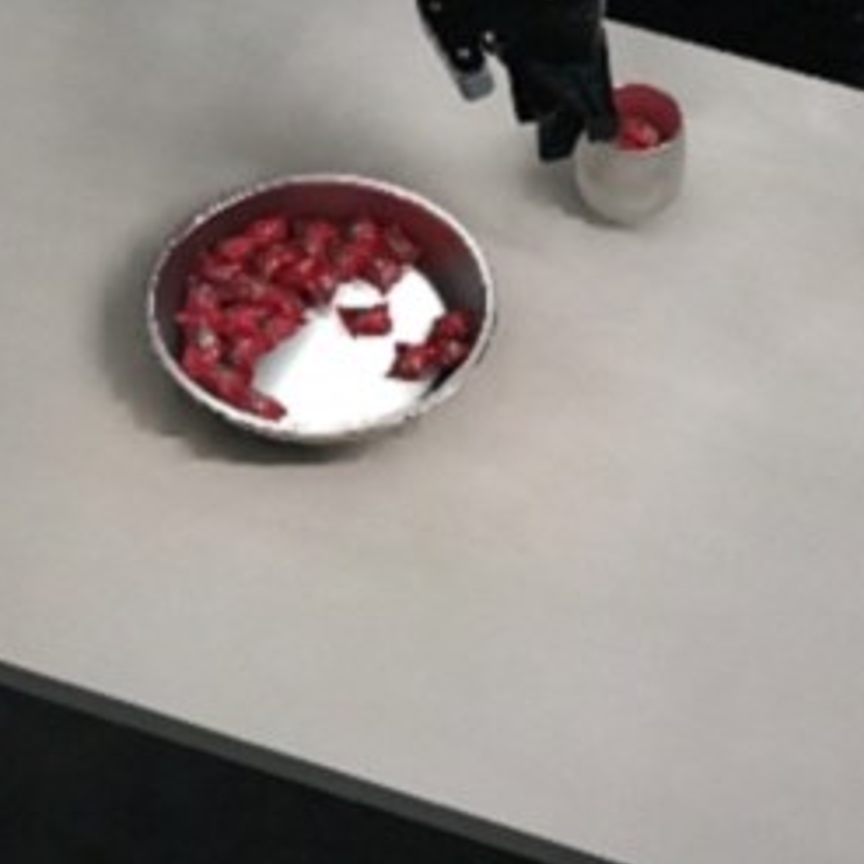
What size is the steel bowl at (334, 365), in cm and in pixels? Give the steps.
Actual size ≈ 23.0 cm
Edge pixels: (144, 307), (495, 307)
Apparent size = 495 − 144 = 351 px
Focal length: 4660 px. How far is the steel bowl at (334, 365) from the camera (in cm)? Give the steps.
Distance = focal length × actual size ÷ apparent size = 4660 × 23.0 ÷ 351 = 305.4 cm
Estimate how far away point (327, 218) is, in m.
3.142
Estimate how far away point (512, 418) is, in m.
3.040
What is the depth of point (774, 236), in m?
3.146
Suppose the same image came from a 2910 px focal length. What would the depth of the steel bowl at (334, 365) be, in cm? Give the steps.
Distance = focal length × actual size ÷ apparent size = 2910 × 23.0 ÷ 351 = 190.7 cm
